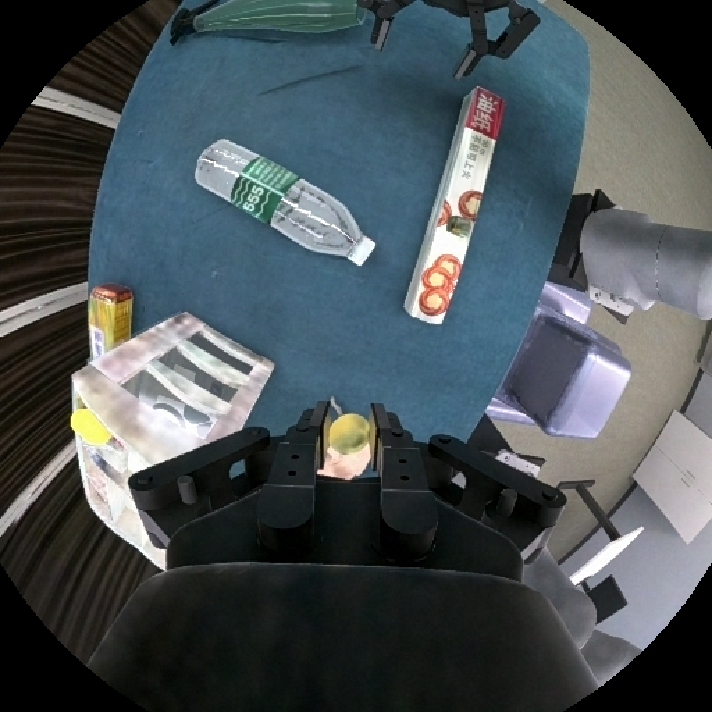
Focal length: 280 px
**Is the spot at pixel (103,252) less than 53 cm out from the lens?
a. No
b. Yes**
b

